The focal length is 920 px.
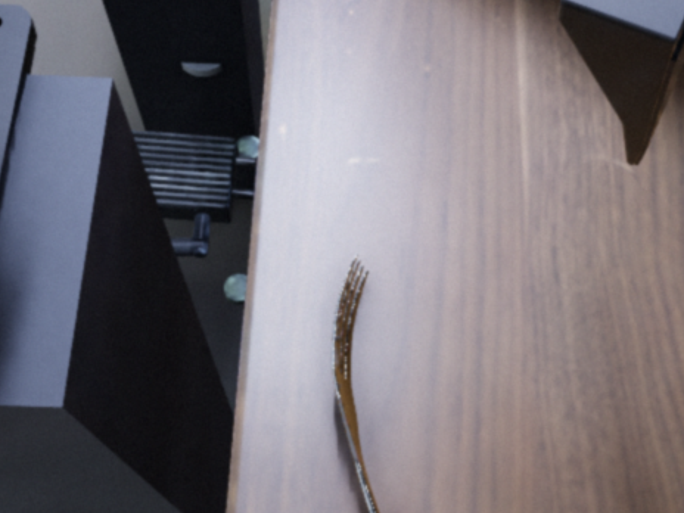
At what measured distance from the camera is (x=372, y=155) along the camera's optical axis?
37.4 cm

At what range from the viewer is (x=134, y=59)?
101.1 cm

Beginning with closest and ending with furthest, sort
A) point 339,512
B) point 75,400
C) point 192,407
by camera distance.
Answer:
1. point 339,512
2. point 75,400
3. point 192,407

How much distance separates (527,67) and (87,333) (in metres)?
0.215

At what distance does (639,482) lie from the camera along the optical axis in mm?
329

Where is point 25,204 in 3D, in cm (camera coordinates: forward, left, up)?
(36.3, 12.5, 2.1)

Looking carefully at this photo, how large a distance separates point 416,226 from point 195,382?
37.3 centimetres

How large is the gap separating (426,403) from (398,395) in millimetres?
11

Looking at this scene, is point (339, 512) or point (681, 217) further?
point (681, 217)

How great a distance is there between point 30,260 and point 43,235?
1.1 cm

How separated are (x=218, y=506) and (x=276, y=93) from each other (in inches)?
24.17

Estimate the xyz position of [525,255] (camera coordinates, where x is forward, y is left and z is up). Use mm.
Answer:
(360, -72, 0)

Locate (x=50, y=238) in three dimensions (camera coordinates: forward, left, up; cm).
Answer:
(35.8, 11.4, 0.7)

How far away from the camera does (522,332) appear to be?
1.143 ft

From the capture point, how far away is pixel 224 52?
99.3 centimetres

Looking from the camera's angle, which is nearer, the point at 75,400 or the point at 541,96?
the point at 75,400

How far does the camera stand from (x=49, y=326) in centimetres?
34.5

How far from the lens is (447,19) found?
0.400 metres

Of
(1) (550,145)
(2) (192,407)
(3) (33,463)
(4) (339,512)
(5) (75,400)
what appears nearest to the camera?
(4) (339,512)

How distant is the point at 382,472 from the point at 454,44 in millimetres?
185

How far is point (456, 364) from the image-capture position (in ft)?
1.125

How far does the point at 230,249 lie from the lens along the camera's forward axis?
1289mm
